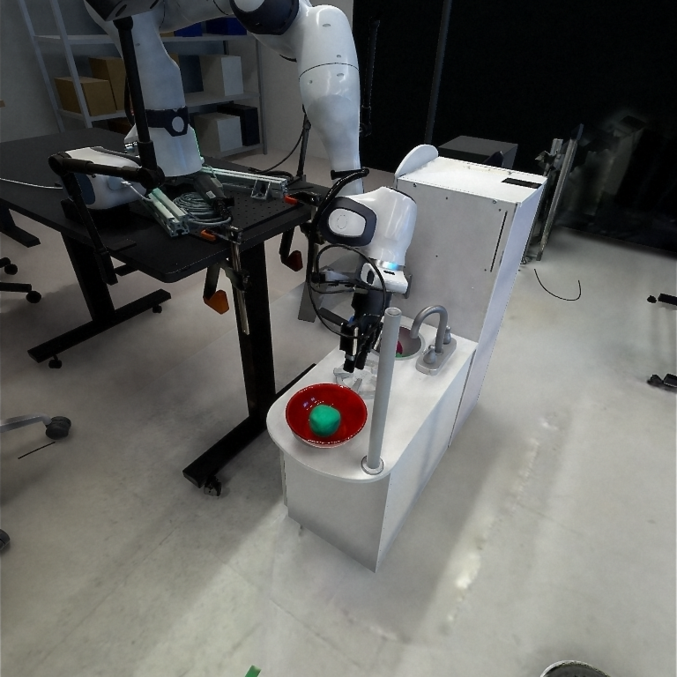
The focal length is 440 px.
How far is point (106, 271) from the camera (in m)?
0.864
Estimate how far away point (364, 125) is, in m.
1.089
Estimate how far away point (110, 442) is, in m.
1.427
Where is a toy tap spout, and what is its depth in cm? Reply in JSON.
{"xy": [419, 321], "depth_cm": 101.7}
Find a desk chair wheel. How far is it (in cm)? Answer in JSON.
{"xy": [57, 425], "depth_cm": 139.7}
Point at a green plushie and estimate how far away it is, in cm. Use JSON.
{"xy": [329, 416], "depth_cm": 84.3}
